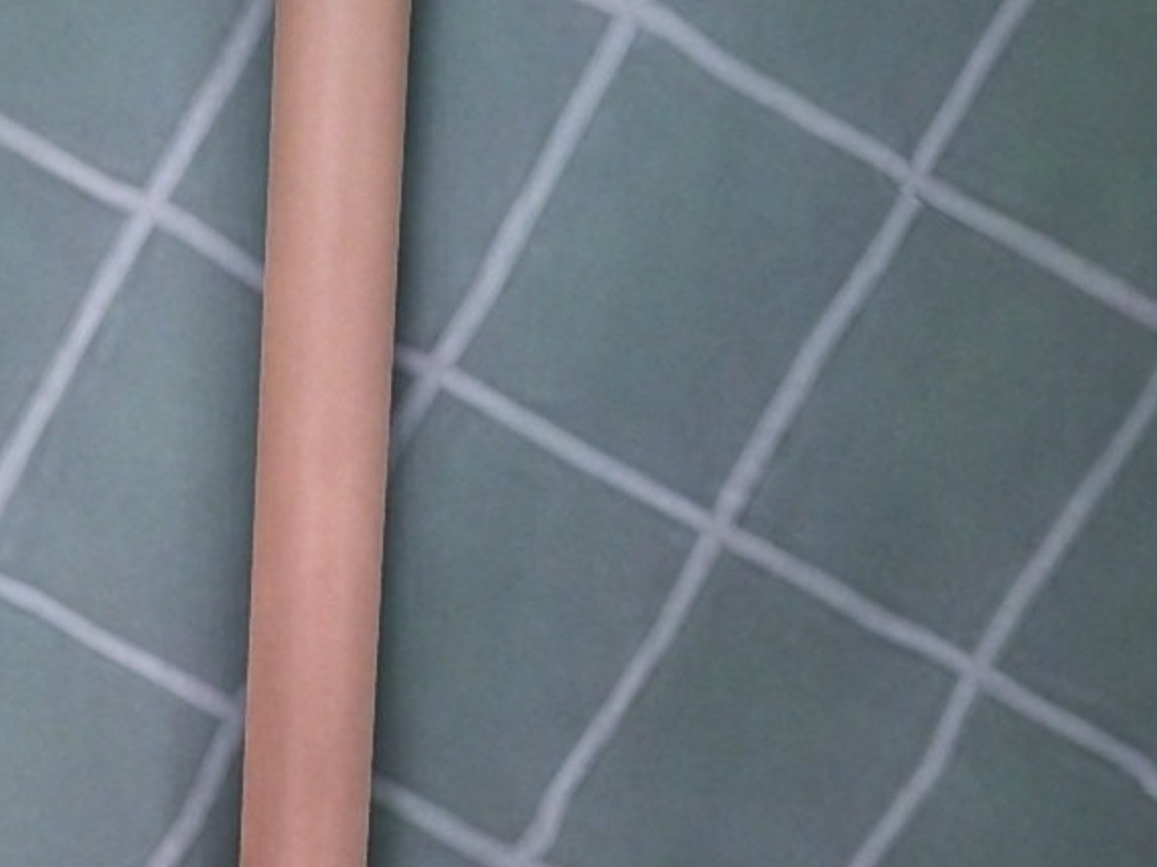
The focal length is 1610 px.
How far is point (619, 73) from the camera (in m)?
0.19
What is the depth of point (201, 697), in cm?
19.9
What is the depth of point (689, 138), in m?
0.19
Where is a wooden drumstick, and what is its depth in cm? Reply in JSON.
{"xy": [327, 468], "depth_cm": 18.0}
